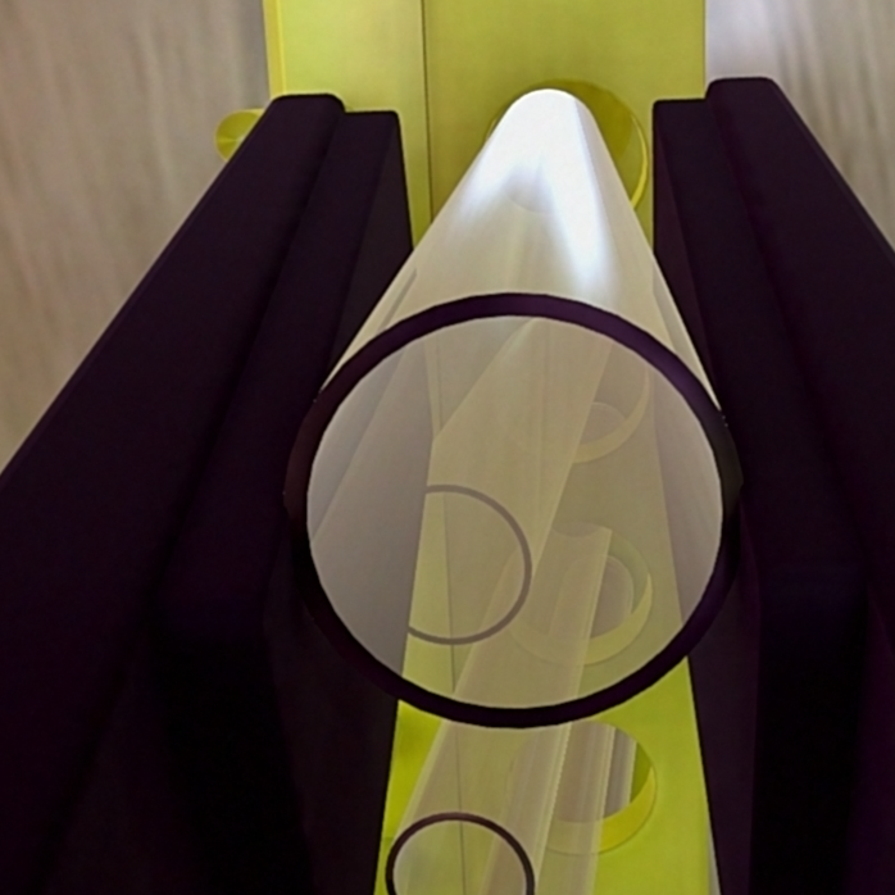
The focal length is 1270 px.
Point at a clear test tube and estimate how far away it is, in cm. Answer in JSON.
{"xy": [527, 409], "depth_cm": 7.4}
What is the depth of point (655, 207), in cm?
7.1
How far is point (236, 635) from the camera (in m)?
0.036
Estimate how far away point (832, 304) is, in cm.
4.8
